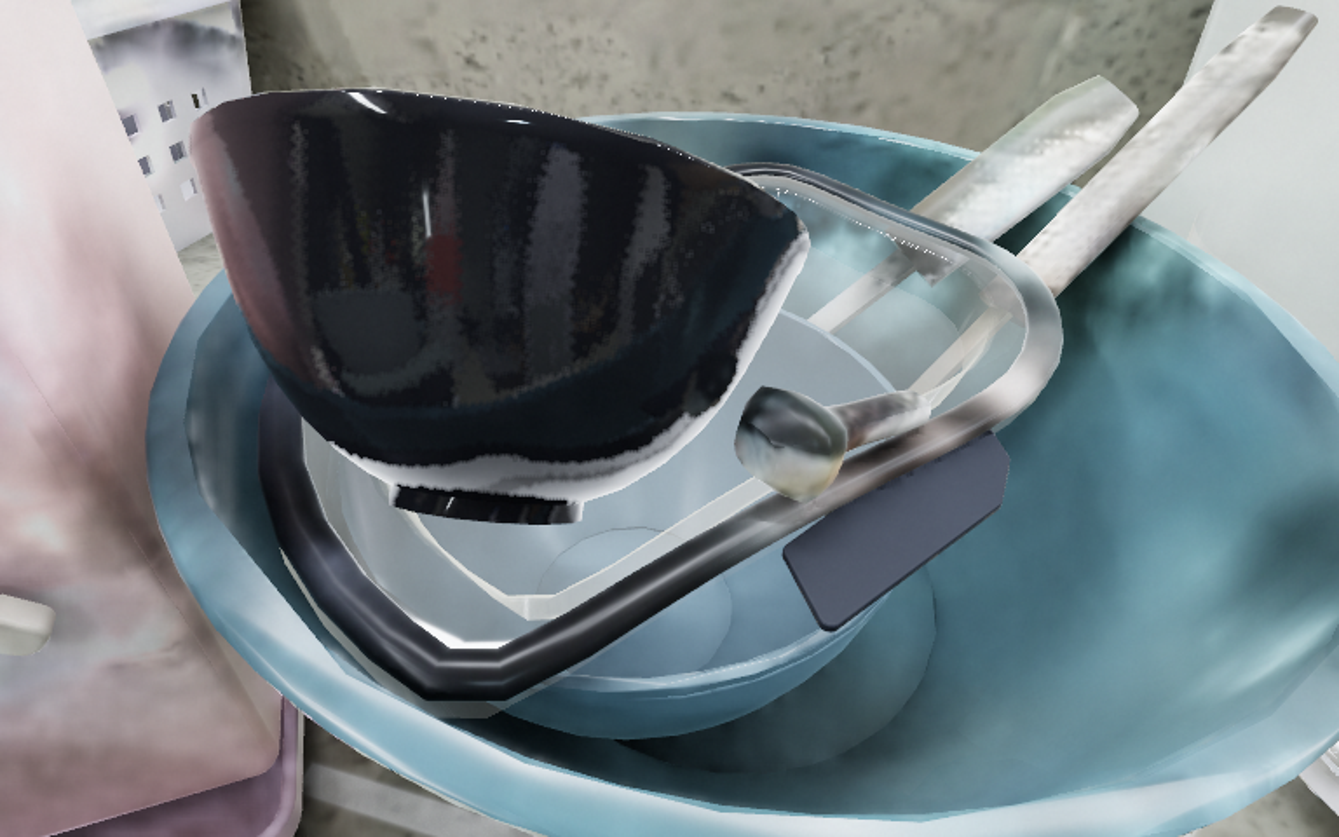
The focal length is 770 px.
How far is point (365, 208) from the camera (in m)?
0.099
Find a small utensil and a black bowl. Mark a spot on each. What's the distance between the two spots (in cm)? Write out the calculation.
Small utensil: at (811, 455), depth ≈ 13.6 cm
Black bowl: at (616, 271), depth ≈ 10.5 cm
Gap in the image plane ≈ 4.2 cm
Depth gap = 13.6 - 10.5 = 3.1 cm
Straight-line distance = √(gap in the image plane² + depth gap²) = √(4.2² + 3.1²) = 5.2 cm
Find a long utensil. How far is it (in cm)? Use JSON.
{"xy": [1259, 53], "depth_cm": 21.6}
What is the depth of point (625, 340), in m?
0.111
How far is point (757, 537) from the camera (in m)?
0.140
